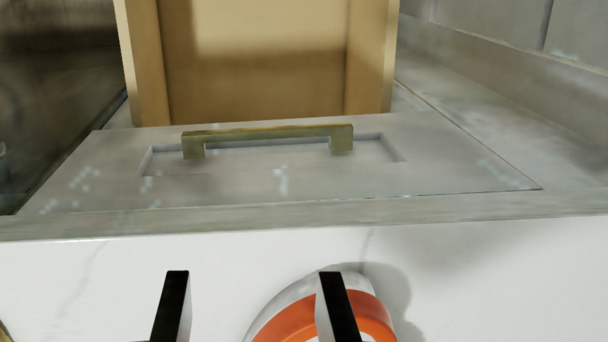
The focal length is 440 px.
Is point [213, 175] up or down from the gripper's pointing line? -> down
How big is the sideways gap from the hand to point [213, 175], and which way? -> left 2.7cm
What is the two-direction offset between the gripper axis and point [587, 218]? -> right 18.7cm; down 3.3cm
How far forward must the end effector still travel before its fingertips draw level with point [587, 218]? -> 9.2cm
